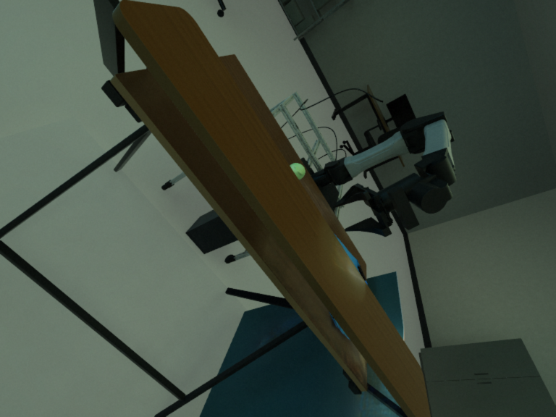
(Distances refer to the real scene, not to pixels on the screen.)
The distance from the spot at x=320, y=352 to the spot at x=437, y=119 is 82 centimeters.
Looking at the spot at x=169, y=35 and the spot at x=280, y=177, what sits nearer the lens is the spot at x=169, y=35.
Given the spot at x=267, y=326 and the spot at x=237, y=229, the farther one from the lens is the spot at x=267, y=326.
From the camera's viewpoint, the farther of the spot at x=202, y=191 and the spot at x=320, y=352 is the spot at x=320, y=352.
